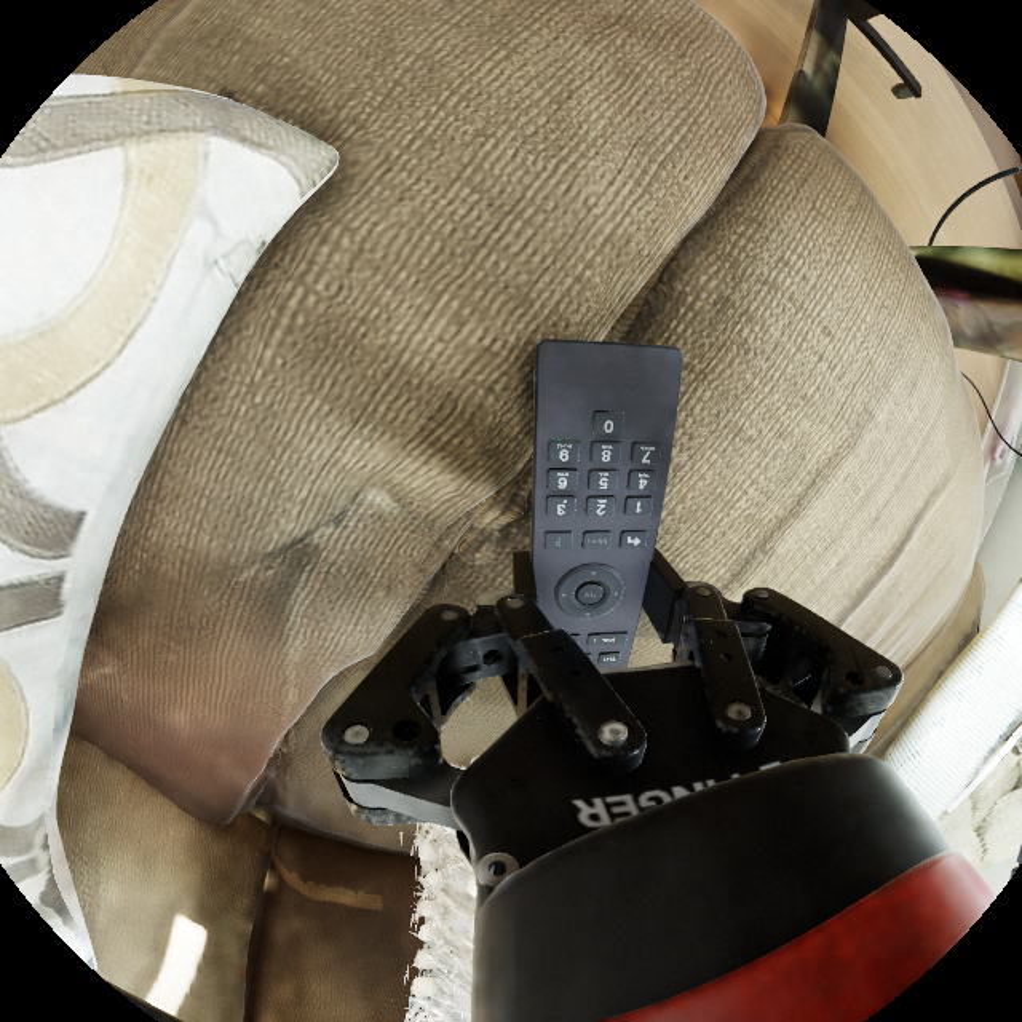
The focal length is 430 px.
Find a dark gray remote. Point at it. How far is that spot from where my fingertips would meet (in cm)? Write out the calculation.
Where the fingertips would meet: pixel (584, 570), depth ≈ 16.9 cm
Dark gray remote: pixel (593, 438), depth ≈ 12.9 cm
Forward = object depth − fingertip depth = 12.9 − 16.9 = -4.0 cm
Right of the fingertips ≈ -0.4 cm
Down from the fingertips ≈ -4.6 cm
Straight-line distance = √(forward² + right² + down²) = √((-4.0)² + (-0.4)² + (-4.6)²) = 6.1 cm
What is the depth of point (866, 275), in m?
0.14
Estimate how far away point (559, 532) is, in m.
0.14
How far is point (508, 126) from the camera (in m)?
0.10
